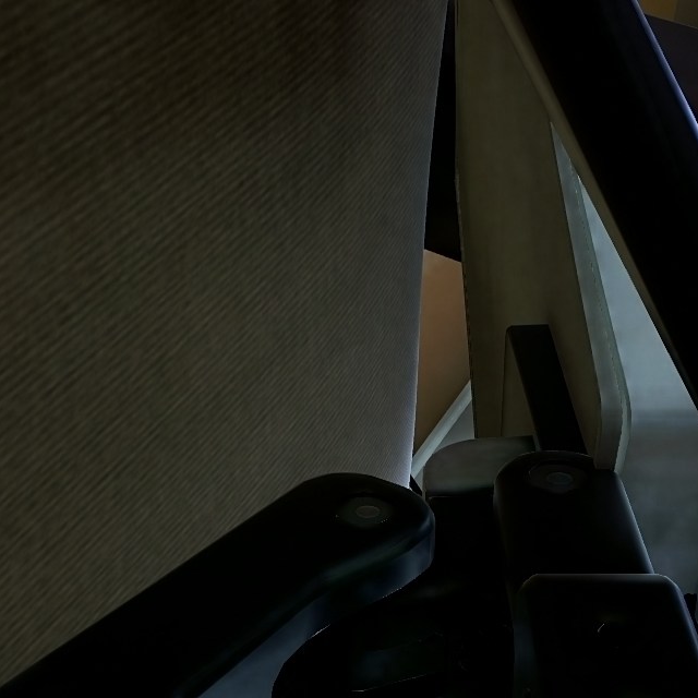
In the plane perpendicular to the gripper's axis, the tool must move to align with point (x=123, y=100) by 0.08 meters to the left and 0.01 meters up.
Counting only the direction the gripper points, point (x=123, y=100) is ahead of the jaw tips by 0.12 meters.
